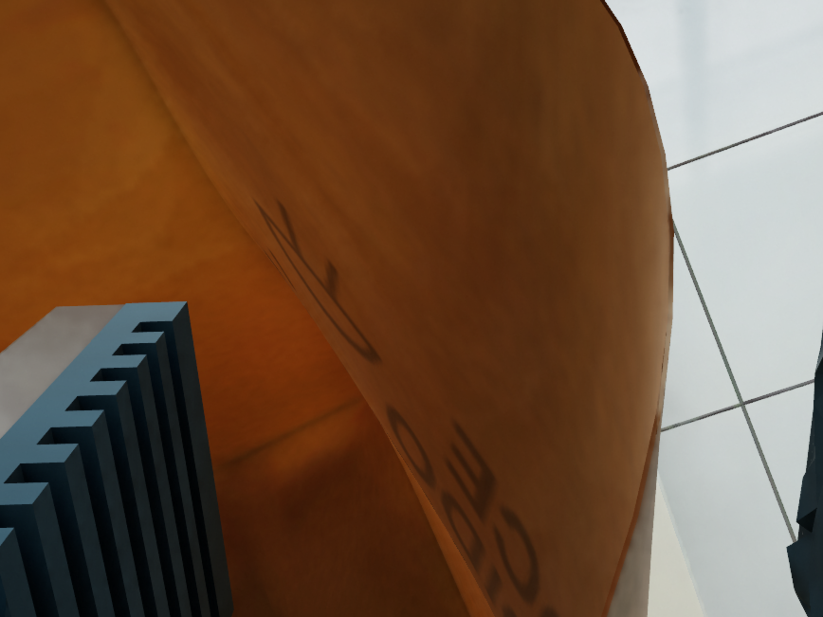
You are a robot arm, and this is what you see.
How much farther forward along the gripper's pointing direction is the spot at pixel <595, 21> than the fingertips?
about 1.6cm
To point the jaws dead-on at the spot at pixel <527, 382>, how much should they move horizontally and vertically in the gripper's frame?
right 0.5cm and down 1.5cm
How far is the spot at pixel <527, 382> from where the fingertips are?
about 5.5cm
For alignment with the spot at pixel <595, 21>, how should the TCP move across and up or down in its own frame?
right 0.7cm and up 2.7cm
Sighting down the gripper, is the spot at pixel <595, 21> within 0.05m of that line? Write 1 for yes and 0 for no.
1
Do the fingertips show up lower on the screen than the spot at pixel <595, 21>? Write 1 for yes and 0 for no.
1
